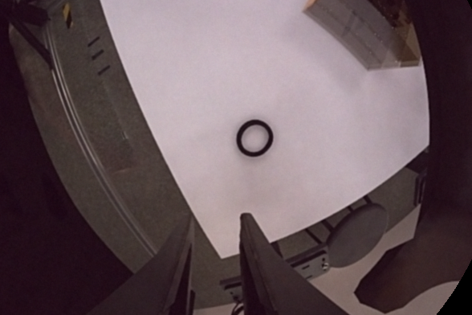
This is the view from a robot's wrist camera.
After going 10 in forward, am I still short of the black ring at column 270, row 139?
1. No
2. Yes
1. No
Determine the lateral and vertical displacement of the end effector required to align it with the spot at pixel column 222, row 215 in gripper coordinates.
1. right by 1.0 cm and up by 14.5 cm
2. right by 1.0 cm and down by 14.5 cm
2. right by 1.0 cm and down by 14.5 cm
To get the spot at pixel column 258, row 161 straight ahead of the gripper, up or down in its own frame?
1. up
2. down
2. down
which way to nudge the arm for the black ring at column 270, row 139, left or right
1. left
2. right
2. right
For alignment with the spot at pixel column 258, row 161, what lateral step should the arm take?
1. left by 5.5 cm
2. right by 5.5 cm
2. right by 5.5 cm
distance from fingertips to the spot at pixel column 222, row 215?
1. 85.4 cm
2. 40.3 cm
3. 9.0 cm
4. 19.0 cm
4. 19.0 cm
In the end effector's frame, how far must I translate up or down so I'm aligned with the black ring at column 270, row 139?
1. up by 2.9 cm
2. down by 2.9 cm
2. down by 2.9 cm
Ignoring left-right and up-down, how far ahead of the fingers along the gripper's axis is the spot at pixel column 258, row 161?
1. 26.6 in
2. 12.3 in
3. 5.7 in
3. 5.7 in
